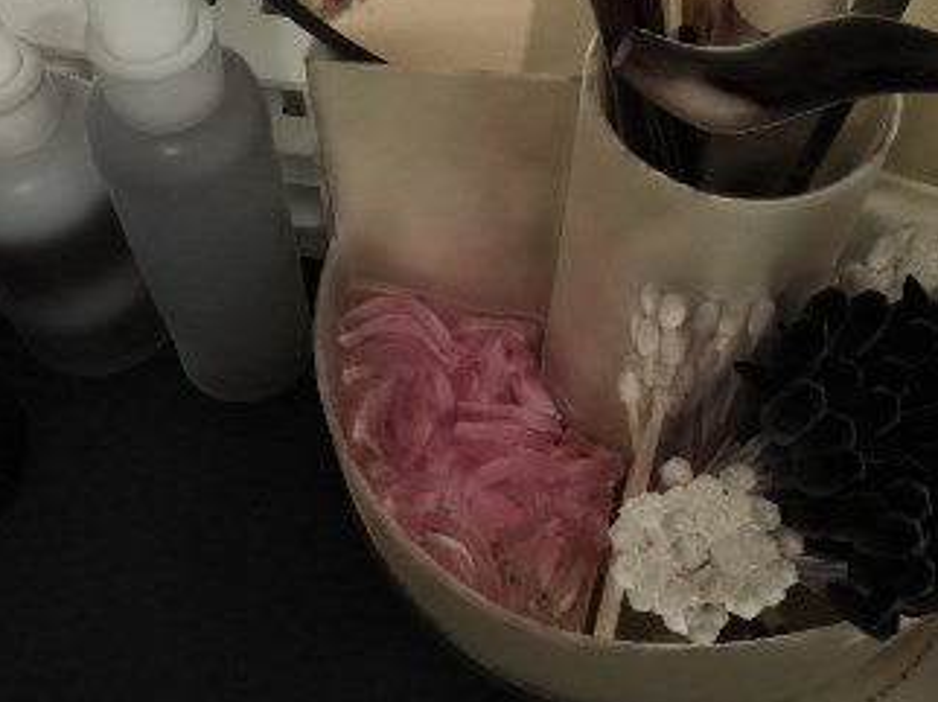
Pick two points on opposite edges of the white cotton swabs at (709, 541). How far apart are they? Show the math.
Physical size ≈ 2.6 cm
Edge pixels: (629, 598), (767, 501)
Size in pixels = √((767 − 629)² + (598 − 501)²) = 169 px
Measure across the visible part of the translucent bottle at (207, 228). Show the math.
Physical size ≈ 3.3 cm
Edge pixels: (131, 250), (287, 207)
Size in pixels = √((287 − 131)² + (250 − 207)²) = 162 px
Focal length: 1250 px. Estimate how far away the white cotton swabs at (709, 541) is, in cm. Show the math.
Depth = focal length × physical size ÷ size in pixels = 1250 × 2.6 ÷ 169 = 19.2 cm
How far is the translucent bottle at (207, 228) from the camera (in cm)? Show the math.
Depth = focal length × physical size ÷ size in pixels = 1250 × 3.3 ÷ 162 = 25.5 cm
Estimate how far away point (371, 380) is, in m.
0.271
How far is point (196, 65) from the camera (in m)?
0.215
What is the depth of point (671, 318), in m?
0.203
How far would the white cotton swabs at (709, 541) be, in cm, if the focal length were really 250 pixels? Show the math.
Depth = focal length × physical size ÷ size in pixels = 250 × 2.6 ÷ 169 = 3.8 cm
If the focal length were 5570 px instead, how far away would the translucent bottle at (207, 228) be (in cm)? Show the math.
Depth = focal length × physical size ÷ size in pixels = 5570 × 3.3 ÷ 162 = 113.5 cm
